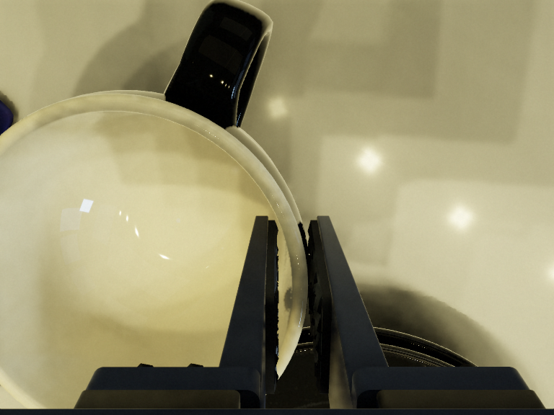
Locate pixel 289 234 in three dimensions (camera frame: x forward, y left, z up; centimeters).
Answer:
(15.5, -0.3, -0.7)

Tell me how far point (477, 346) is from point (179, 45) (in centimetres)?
16.3

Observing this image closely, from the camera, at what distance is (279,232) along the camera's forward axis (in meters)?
0.201

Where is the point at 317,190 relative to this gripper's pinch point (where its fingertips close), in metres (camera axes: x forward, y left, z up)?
(0.047, -0.011, 0.022)

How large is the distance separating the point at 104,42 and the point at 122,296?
0.094 meters

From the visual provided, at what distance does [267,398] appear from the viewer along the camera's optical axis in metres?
0.231

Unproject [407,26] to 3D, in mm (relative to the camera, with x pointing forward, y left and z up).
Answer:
(207, -45, 62)

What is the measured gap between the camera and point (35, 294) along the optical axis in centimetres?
19.9

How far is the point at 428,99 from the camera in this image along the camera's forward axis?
0.700ft

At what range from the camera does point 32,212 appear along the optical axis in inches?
7.71

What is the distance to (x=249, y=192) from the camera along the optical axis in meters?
0.208

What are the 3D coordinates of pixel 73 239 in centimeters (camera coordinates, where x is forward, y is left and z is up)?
(21.5, 7.2, -1.1)

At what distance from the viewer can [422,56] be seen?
209 millimetres

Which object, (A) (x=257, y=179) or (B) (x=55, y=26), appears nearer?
(A) (x=257, y=179)

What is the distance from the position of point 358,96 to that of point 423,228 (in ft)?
0.181

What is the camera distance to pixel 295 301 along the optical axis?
0.526 feet

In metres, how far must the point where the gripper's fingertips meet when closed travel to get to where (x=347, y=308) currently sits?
0.059

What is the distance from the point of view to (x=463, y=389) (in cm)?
8.9

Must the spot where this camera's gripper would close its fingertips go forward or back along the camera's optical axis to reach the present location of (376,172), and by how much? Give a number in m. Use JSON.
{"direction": "forward", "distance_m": 0.042}

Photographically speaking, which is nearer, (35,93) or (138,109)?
(138,109)

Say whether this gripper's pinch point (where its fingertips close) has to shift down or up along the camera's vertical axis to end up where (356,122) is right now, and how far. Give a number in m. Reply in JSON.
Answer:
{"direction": "up", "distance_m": 0.046}

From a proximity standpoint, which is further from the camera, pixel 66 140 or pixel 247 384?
pixel 66 140

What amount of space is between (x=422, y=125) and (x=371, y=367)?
0.139m

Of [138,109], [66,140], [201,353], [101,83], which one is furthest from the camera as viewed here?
[101,83]

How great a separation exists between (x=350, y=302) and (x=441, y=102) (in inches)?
4.39

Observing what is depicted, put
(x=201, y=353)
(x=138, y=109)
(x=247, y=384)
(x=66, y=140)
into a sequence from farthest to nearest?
(x=201, y=353) > (x=66, y=140) > (x=138, y=109) > (x=247, y=384)

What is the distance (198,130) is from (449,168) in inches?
4.24
